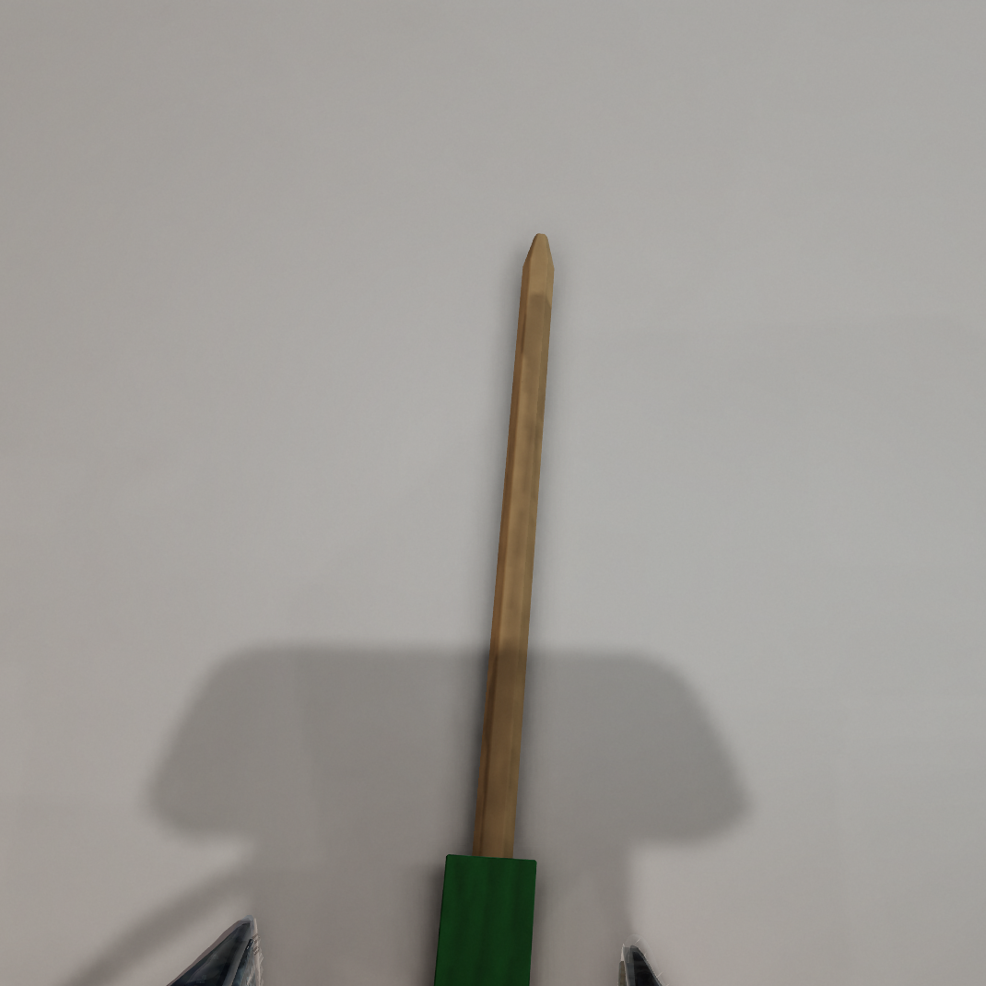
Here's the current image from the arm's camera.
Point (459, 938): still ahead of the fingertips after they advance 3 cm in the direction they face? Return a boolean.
False
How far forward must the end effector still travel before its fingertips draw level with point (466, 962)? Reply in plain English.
The fingertips would draw level with point (466, 962) after a forward move of 0.011 m.
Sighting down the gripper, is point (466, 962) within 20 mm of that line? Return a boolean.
True
